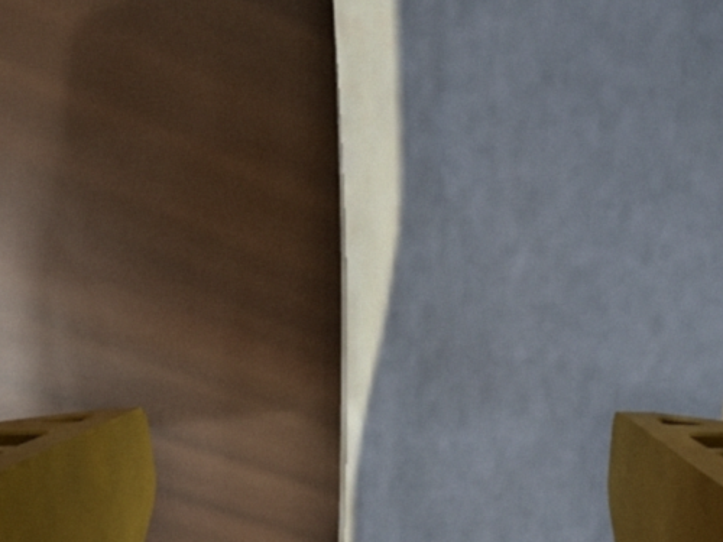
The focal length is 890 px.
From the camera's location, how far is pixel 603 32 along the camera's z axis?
0.118 metres

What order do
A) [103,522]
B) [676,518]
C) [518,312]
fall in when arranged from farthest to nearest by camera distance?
[518,312] > [103,522] > [676,518]

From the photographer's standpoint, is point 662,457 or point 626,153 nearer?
point 662,457

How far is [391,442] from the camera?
0.440 ft

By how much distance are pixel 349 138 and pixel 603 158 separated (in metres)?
0.036

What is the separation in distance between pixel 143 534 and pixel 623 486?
2.59 inches

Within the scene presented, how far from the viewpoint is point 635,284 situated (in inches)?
5.09

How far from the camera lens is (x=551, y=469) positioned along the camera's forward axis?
137mm

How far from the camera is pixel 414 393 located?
0.433 ft

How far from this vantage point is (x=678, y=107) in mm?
122

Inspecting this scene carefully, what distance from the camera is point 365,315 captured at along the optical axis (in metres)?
0.128

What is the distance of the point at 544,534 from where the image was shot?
0.140 metres

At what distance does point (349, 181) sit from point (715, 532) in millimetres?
69

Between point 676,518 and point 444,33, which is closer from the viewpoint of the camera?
point 676,518

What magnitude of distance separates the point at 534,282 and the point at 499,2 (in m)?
0.039

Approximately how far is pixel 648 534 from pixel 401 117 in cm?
6.2

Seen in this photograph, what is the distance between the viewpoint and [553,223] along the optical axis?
0.126 m

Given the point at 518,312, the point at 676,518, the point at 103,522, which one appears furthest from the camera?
the point at 518,312

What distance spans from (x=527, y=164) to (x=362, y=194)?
0.076 feet

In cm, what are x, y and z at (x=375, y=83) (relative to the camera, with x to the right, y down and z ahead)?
(0.2, -2.5, 11.9)

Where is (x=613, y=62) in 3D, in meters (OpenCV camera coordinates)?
(0.034, -0.028, 0.119)

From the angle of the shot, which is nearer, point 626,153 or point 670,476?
point 670,476

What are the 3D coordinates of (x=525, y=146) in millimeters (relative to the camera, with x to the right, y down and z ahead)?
(23, -17, 122)
